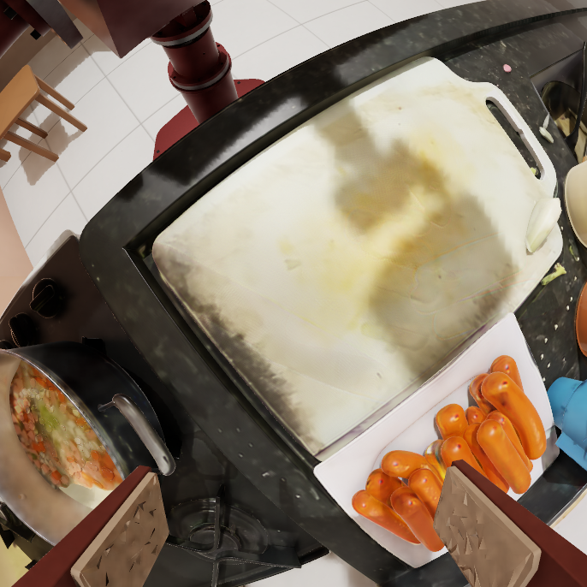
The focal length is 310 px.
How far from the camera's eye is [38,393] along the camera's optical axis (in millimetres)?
267

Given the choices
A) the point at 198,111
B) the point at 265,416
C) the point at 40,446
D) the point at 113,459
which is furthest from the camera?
the point at 198,111

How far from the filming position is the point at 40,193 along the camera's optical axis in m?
1.21

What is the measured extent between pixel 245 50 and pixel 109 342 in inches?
61.42

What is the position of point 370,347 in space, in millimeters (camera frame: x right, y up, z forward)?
(62, -43, 237)

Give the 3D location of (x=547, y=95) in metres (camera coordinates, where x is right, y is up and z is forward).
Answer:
(0.486, 0.381, 0.351)

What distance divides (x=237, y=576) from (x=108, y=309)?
0.48m

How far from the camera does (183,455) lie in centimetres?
34.2

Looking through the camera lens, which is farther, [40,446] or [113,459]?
[40,446]

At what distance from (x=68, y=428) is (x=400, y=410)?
364 millimetres

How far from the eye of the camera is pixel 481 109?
22.8 cm

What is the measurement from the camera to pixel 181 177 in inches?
8.47

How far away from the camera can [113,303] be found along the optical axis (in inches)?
8.62

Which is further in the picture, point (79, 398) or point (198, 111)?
point (198, 111)

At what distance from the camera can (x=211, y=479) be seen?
0.34 meters

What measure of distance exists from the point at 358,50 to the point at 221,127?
0.15 meters

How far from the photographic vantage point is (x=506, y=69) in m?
0.23
